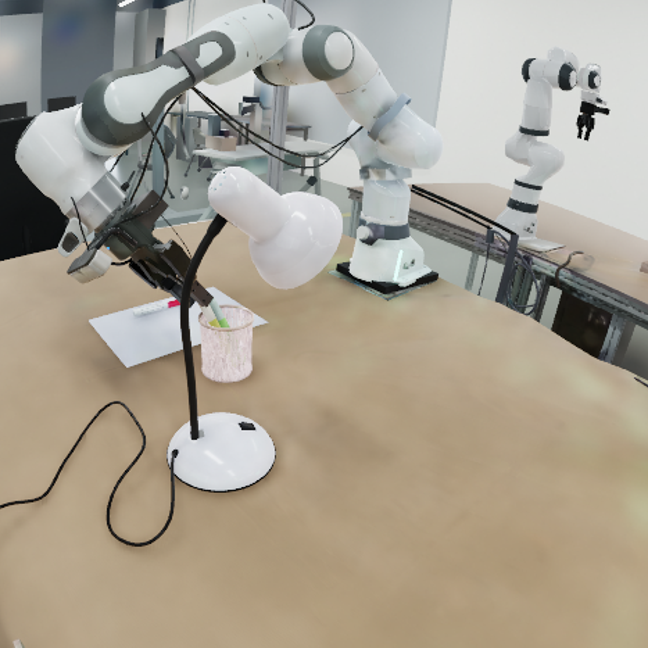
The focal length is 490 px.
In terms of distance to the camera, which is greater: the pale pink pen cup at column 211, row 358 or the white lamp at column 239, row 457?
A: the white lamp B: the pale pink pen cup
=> B
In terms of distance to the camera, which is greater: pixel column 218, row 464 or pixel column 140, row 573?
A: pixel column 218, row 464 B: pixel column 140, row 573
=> A
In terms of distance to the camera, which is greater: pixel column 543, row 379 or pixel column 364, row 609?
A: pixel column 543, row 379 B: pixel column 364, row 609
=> A
